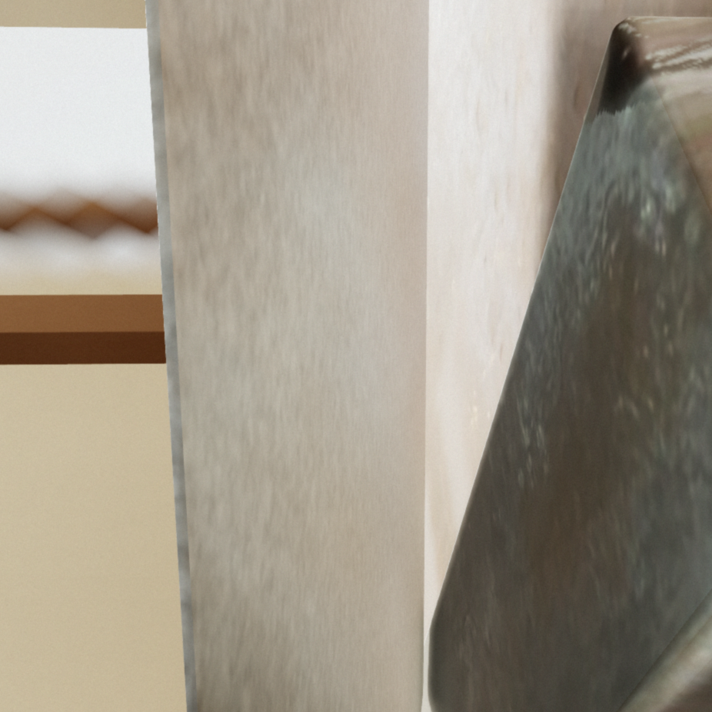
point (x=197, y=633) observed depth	0.08 m
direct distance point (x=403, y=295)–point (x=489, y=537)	0.09 m
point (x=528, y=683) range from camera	0.26 m
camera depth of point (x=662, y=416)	0.17 m
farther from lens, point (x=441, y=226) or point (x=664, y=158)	Point (x=441, y=226)
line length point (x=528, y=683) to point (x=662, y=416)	0.12 m
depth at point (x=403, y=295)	0.27 m
